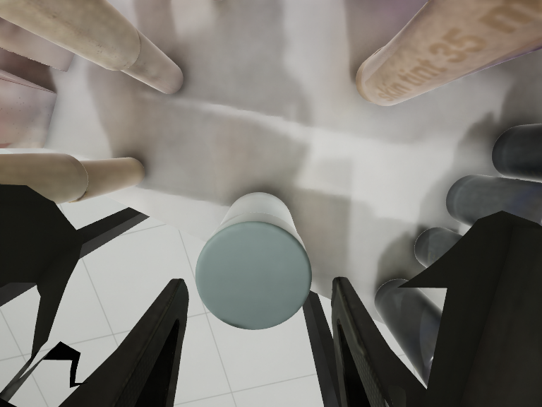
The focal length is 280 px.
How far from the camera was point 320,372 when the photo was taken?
0.604 meters

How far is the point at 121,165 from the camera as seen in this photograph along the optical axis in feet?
0.444

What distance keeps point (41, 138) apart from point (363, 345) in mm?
185

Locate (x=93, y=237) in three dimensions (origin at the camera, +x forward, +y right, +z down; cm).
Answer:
(62.2, -40.0, 7.6)

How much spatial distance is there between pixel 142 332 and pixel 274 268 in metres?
0.046

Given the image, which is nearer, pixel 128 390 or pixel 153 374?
pixel 128 390

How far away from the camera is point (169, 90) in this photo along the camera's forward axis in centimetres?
14.3

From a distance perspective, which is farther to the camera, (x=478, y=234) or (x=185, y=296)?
(x=185, y=296)

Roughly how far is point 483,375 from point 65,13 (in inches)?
3.70

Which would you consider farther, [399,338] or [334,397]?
[334,397]

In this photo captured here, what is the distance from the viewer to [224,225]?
0.101 m

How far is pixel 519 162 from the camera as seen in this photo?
14.2 centimetres

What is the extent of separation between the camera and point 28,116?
5.43 inches

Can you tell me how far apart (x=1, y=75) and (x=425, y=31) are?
0.172 metres

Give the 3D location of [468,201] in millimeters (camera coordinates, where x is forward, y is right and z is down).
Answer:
(146, 104, -1)

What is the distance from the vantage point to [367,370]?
7.6 cm

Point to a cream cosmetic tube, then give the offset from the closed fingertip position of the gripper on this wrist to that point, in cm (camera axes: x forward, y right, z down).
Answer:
(151,73), offset (-0.2, -4.5, -8.8)

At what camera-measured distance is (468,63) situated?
0.083 metres
